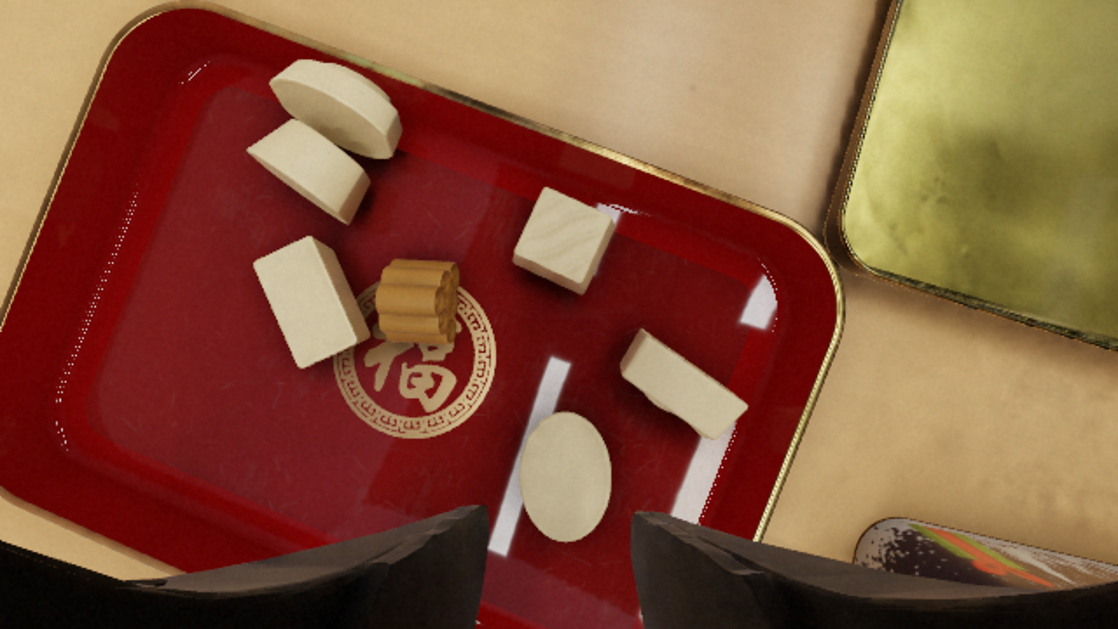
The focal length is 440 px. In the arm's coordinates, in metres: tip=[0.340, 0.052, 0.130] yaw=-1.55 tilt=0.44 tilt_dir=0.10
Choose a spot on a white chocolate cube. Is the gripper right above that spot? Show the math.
White chocolate cube: at (575, 235)
Spot straight below the gripper: (565, 447)
Error right in the image ≈ 0.003 m
Error up in the image ≈ 0.065 m
Image right, in the arm's axes = (cos(yaw), sin(yaw)) = (cos(-1.55), sin(-1.55)) = (0.021, -1.000)
Image up, in the arm's axes = (-sin(yaw), cos(yaw)) = (1.000, 0.021)
Move = error right × image right + error up × image up = 0.003 × (0.021, -1.000) + 0.065 × (1.000, 0.021) = (0.065, -0.002) m
Target = tip + move = (0.340, 0.052) + (0.065, -0.002) = (0.405, 0.050) m
Distance to move = √(0.065² + (-0.002)²) = 0.065 m
Lined up (within 0.02 m)? 0.065 ≥ 0.02, so no
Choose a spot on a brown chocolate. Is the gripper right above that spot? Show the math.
Brown chocolate: at (421, 285)
Spot straight below the gripper: (565, 447)
Error right in the image ≈ -0.043 m
Error up in the image ≈ 0.050 m
Image right, in the arm's axes = (cos(yaw), sin(yaw)) = (cos(-1.55), sin(-1.55)) = (0.021, -1.000)
Image up, in the arm's axes = (-sin(yaw), cos(yaw)) = (1.000, 0.021)
Move = error right × image right + error up × image up = -0.043 × (0.021, -1.000) + 0.050 × (1.000, 0.021) = (0.049, 0.044) m
Target = tip + move = (0.340, 0.052) + (0.049, 0.044) = (0.389, 0.096) m
Distance to move = √(0.049² + 0.044²) = 0.066 m
Lined up (within 0.02 m)? 0.066 ≥ 0.02, so no
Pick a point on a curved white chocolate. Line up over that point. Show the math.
Curved white chocolate: at (336, 88)
Spot straight below the gripper: (565, 447)
Error right in the image ≈ -0.065 m
Error up in the image ≈ 0.105 m
Image right, in the arm's axes = (cos(yaw), sin(yaw)) = (cos(-1.55), sin(-1.55)) = (0.021, -1.000)
Image up, in the arm's axes = (-sin(yaw), cos(yaw)) = (1.000, 0.021)
Move = error right × image right + error up × image up = -0.065 × (0.021, -1.000) + 0.105 × (1.000, 0.021) = (0.104, 0.067) m
Target = tip + move = (0.340, 0.052) + (0.104, 0.067) = (0.444, 0.119) m
Distance to move = √(0.104² + 0.067²) = 0.124 m
Already lined up (within 0.02 m)? 0.124 ≥ 0.02, so no
